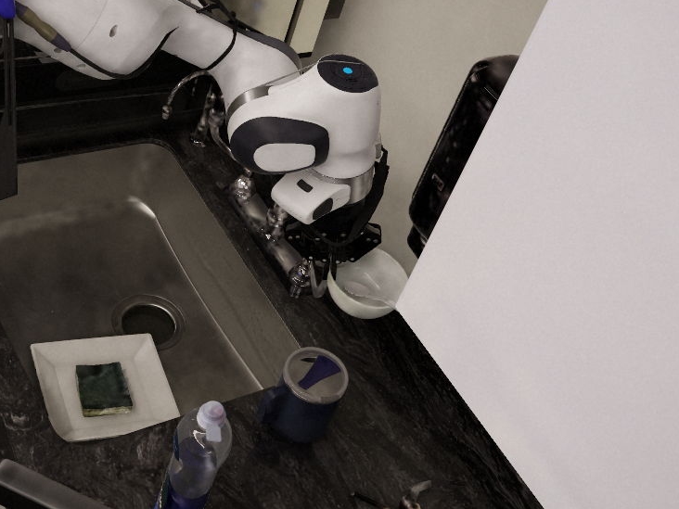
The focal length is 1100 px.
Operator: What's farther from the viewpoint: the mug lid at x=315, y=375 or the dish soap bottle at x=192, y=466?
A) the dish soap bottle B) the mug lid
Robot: B)
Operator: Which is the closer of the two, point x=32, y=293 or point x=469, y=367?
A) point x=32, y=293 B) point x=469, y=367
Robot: B)
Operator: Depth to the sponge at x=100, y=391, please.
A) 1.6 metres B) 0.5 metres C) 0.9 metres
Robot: A)
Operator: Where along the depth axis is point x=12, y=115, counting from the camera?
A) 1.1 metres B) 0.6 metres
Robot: A)
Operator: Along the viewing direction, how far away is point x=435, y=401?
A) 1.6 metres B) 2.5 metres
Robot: A)
